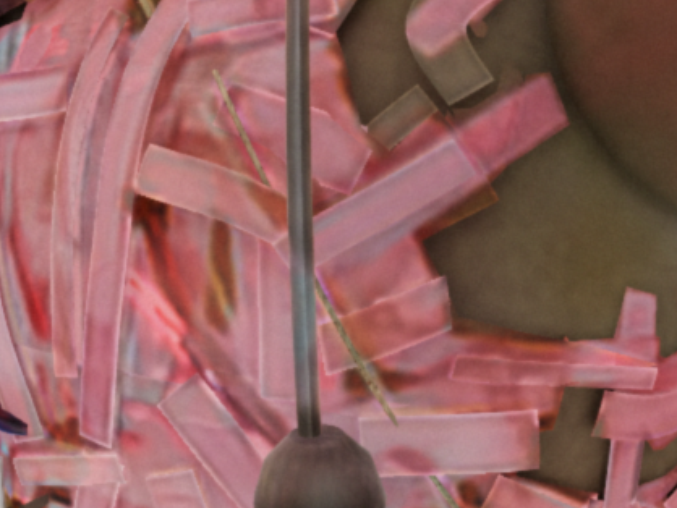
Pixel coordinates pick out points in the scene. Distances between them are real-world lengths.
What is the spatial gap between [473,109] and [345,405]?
9.6 centimetres

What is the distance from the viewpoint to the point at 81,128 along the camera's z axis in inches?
5.57

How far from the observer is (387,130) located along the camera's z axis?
0.470 feet

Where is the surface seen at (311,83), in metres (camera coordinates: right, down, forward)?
(-0.008, -0.050, 0.143)

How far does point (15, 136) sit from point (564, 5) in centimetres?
18.1

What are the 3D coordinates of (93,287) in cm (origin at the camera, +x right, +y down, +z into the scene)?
(-7.2, 0.9, 13.7)

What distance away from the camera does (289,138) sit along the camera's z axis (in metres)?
0.07

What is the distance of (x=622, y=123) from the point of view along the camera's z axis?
124 mm

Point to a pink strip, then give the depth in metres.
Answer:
(178, 117), 0.146 metres

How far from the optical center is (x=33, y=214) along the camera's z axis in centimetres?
14.7

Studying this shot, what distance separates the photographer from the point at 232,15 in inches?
5.46

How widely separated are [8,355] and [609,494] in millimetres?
202

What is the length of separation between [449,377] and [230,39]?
4.79 inches

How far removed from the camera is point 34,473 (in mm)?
144

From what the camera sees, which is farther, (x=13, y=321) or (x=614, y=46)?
(x=13, y=321)

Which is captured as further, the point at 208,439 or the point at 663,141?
the point at 208,439

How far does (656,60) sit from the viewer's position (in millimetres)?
95

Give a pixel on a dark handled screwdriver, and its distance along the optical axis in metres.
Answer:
(316, 468), 0.064 metres
